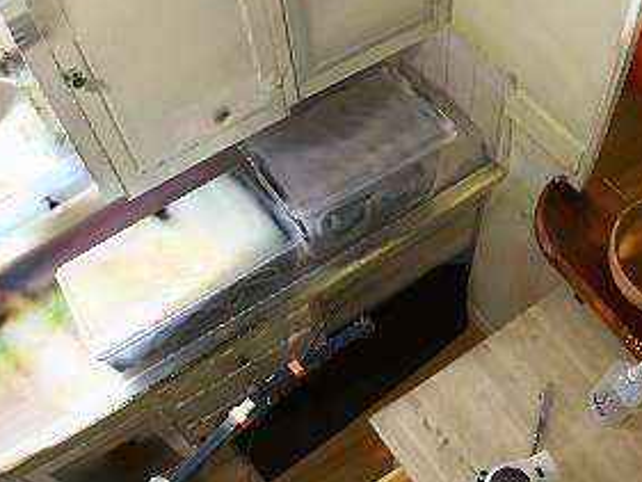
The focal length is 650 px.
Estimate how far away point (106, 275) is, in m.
1.528
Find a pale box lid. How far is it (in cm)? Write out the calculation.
Pixel: (140, 279)
Endpoints: (75, 318), (275, 201)
Apparent size = √((275 − 75)² + (318 − 201)²) = 232 px
True size ≈ 56.6 cm
Distance = focal length × true size / apparent size = 650 × 56.6 / 232 = 158.6 cm
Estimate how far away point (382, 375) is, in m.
2.188
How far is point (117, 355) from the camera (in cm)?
144.1
